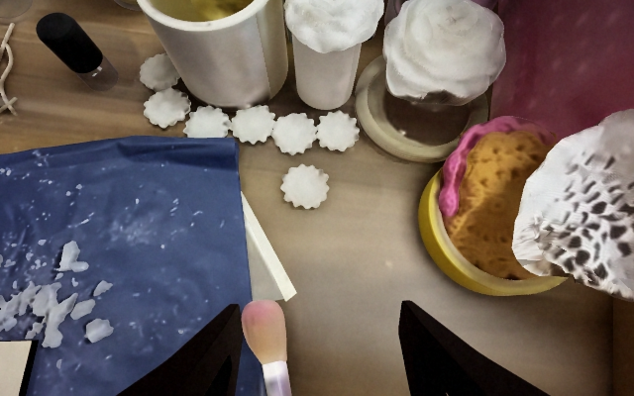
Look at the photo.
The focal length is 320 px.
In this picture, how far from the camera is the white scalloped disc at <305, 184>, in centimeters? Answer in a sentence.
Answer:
The white scalloped disc at <305, 184> sits 20.6 cm from the camera.
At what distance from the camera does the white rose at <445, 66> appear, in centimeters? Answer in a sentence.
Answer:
The white rose at <445, 66> has a depth from the camera of 17.5 cm.
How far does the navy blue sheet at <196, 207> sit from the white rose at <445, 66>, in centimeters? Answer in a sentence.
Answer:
Taking depth into account, the white rose at <445, 66> and the navy blue sheet at <196, 207> are 16.9 cm apart.
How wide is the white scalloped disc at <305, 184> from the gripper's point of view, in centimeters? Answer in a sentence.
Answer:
From the image, the width of the white scalloped disc at <305, 184> is estimated at 2.9 cm.
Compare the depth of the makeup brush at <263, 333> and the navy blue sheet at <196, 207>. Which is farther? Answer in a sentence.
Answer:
Between the makeup brush at <263, 333> and the navy blue sheet at <196, 207>, the more distant from the lens is the navy blue sheet.
